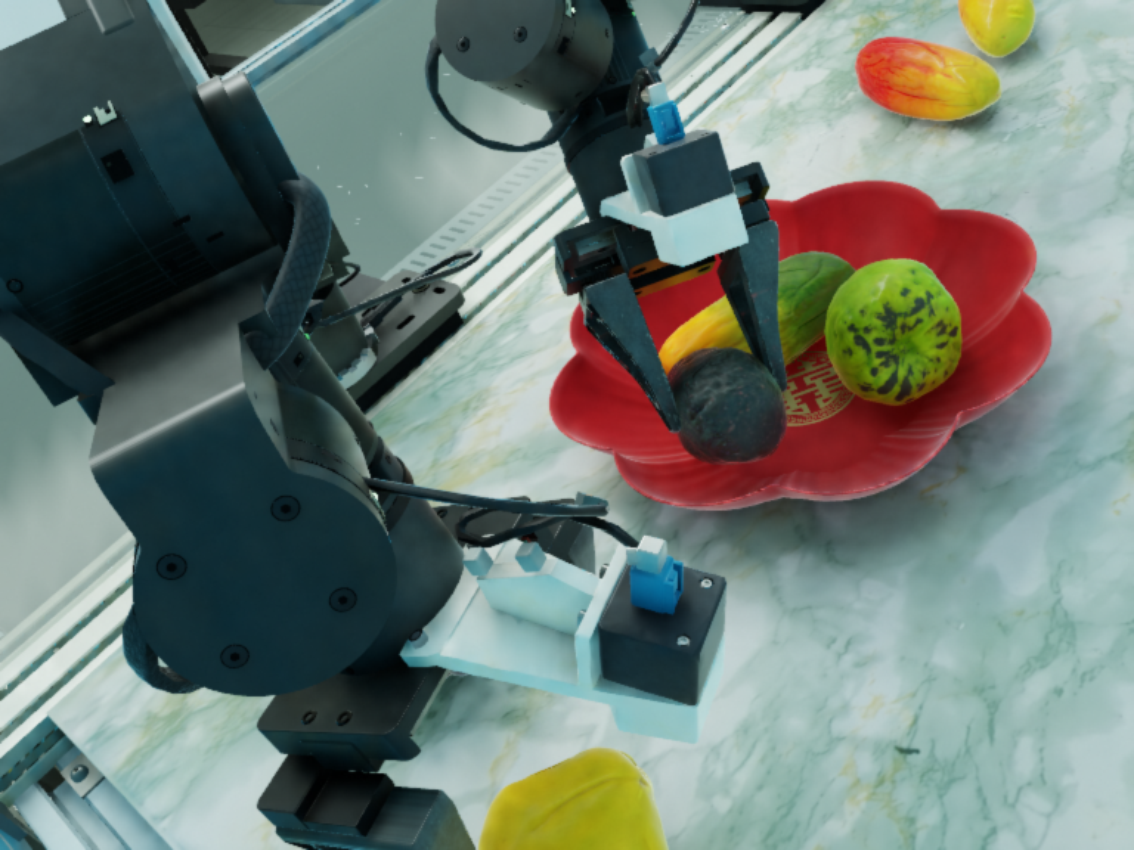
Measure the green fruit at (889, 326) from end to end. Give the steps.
Real size ≈ 6.9 cm
Edge pixels: (857, 270), (927, 392)
Size in pixels = √((927 - 857)² + (392 - 270)²) = 141 px
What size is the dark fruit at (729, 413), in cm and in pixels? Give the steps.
Real size ≈ 5.5 cm
Edge pixels: (719, 348), (738, 463)
Size in pixels = √((738 - 719)² + (463 - 348)²) = 117 px
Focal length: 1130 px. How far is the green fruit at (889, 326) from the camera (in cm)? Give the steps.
Distance = focal length × real size / size in pixels = 1130 × 6.9 / 141 = 55.3 cm
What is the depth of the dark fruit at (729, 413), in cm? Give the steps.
Distance = focal length × real size / size in pixels = 1130 × 5.5 / 117 = 53.1 cm
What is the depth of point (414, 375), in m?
0.747
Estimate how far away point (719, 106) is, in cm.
88.2
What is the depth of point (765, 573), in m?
0.531
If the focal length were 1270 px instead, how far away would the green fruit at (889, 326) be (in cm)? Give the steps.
Distance = focal length × real size / size in pixels = 1270 × 6.9 / 141 = 62.1 cm
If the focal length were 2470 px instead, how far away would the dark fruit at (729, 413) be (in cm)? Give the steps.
Distance = focal length × real size / size in pixels = 2470 × 5.5 / 117 = 116.1 cm
